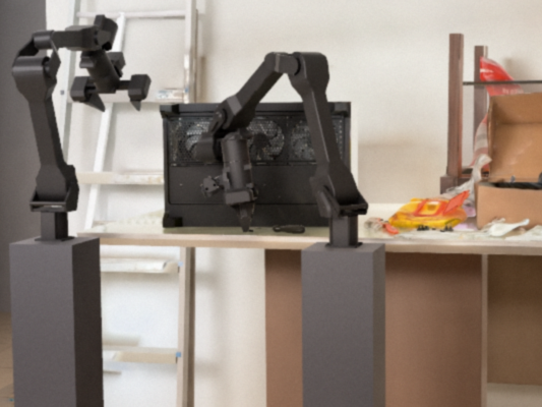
Distance of the yellow wet wipes pack seen at (435, 215) relative to the red sack seen at (492, 71)? Answer in a sentence.
Answer:
The estimated distance from the yellow wet wipes pack seen at (435, 215) to the red sack seen at (492, 71) is 0.71 m.
Give me the direct distance from the surface at (47, 285) to the metal ladder seen at (122, 265). Answer in a sentence.
Answer:
The actual distance between the surface at (47, 285) and the metal ladder seen at (122, 265) is close to 1.11 m.
Distance, the crumpled white wipe seen at (497, 230) to the surface at (350, 402)? Answer in a sentence.
Answer:
The distance from the crumpled white wipe seen at (497, 230) to the surface at (350, 402) is 0.49 m.
Say the depth of the red sack seen at (492, 71). Answer in a sentence.
Answer:
Measured from the camera, the red sack seen at (492, 71) is 3.19 m away.
